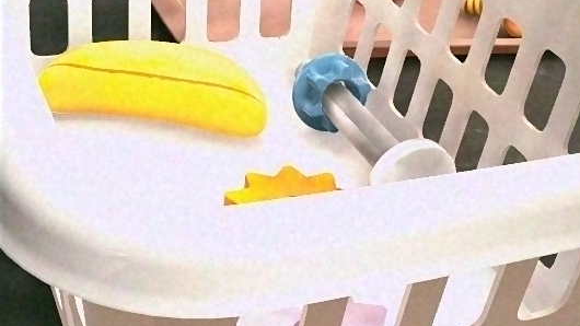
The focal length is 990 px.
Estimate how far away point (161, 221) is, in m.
0.171
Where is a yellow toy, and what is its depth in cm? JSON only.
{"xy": [90, 85], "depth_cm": 39.6}
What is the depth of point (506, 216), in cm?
19.7
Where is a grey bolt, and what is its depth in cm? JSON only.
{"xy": [333, 103], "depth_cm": 40.5}
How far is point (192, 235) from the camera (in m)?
0.171
